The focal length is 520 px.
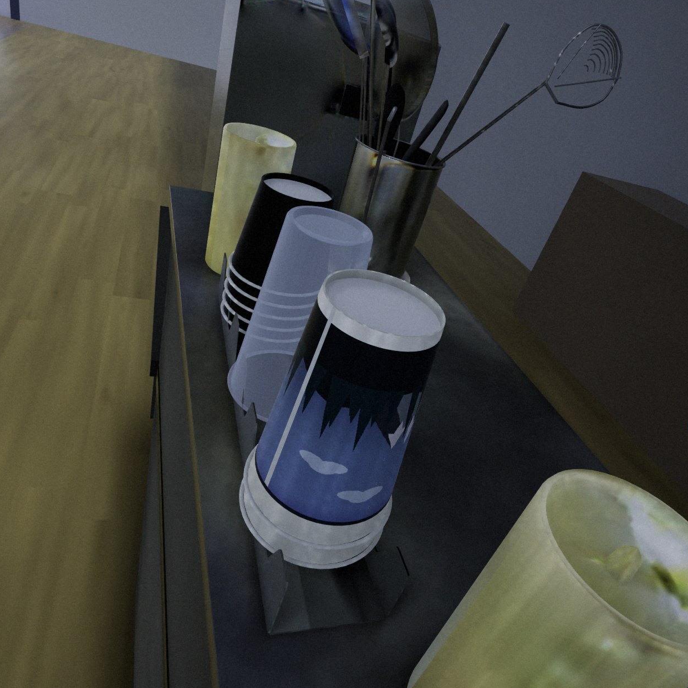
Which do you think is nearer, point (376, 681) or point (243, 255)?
point (376, 681)

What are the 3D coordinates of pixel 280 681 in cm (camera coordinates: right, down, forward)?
(-3.1, 16.3, 25.4)

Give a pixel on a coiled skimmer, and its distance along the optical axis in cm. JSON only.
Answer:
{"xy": [493, 121], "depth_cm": 55.9}

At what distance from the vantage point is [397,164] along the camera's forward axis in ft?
1.80

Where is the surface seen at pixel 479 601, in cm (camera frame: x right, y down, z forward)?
(5.4, 10.3, 21.1)

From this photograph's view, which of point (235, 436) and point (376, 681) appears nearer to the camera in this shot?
point (376, 681)

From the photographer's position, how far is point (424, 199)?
1.920 ft

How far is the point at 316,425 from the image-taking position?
0.25m

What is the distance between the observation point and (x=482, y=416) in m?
0.48

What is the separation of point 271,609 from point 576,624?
0.511 feet

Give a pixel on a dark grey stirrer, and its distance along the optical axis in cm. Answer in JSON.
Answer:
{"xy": [479, 70], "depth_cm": 49.0}

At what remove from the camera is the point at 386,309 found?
250 millimetres

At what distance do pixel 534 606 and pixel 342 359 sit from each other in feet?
0.39

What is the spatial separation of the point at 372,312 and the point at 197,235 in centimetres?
44.5

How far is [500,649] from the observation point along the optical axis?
0.634 feet

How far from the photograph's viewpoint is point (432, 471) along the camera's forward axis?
0.40 meters

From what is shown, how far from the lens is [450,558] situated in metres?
0.34

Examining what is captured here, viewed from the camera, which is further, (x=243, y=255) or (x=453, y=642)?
(x=243, y=255)

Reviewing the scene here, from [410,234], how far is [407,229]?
1.0 cm
